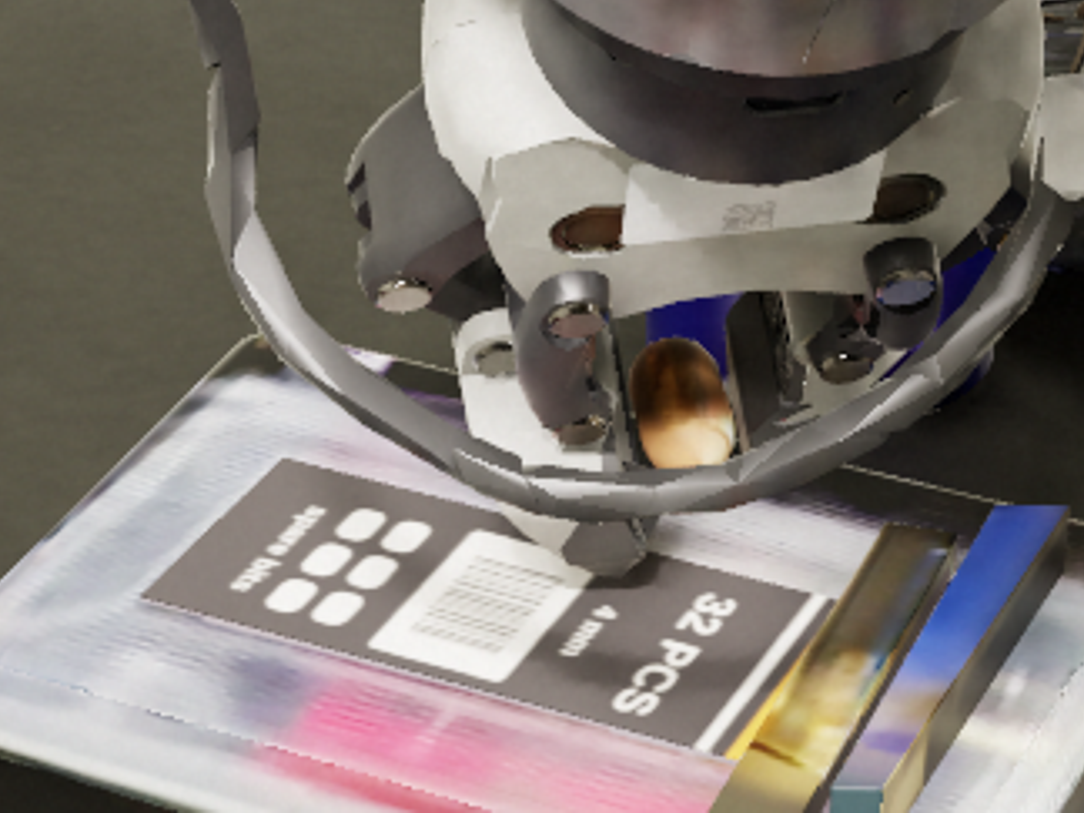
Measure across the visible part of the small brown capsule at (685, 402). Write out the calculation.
Real span ≈ 1.4 cm
Edge pixels: (636, 415), (725, 392)
Span in the image = √((725 − 636)² + (415 − 392)²) = 92 px
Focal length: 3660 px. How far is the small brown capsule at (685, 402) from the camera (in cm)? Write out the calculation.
Distance = focal length × real span / span in the image = 3660 × 1.4 / 92 = 55.7 cm
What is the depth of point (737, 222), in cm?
47.2
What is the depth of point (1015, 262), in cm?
41.7
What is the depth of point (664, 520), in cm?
56.6
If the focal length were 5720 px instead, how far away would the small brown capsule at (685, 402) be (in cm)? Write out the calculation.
Distance = focal length × real span / span in the image = 5720 × 1.4 / 92 = 87.0 cm
